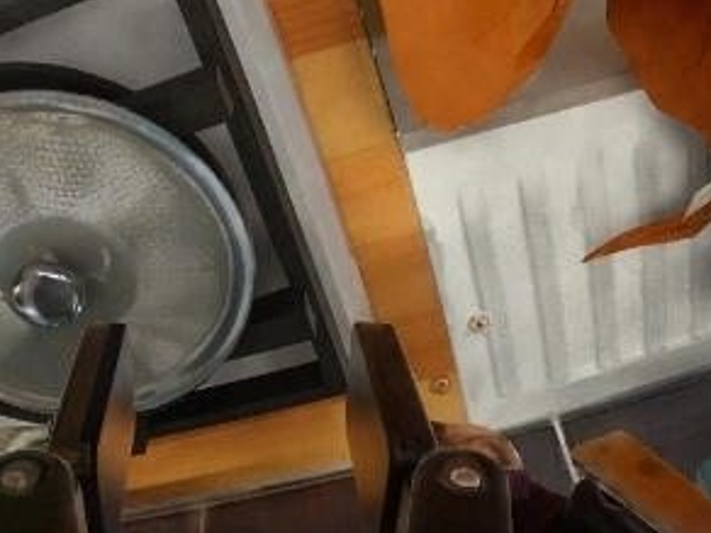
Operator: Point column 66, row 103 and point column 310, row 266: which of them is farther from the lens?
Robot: Between point column 66, row 103 and point column 310, row 266, the more distant from the lens is point column 310, row 266.
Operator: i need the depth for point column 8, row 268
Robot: Point column 8, row 268 is at a depth of 18.2 cm.
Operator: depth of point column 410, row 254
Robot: Point column 410, row 254 has a depth from the camera of 23.9 cm.
